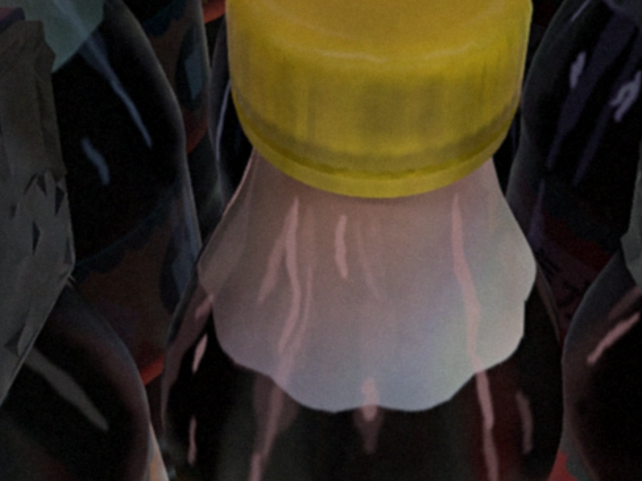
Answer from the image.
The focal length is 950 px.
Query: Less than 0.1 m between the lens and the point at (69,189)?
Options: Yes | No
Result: No
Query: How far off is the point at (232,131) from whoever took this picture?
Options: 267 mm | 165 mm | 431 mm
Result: 165 mm
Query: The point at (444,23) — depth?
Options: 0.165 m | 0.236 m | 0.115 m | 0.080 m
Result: 0.080 m
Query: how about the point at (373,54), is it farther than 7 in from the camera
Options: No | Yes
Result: No
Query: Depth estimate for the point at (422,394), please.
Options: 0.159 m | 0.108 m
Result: 0.108 m
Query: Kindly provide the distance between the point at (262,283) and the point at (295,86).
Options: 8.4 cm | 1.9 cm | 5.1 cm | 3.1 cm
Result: 3.1 cm
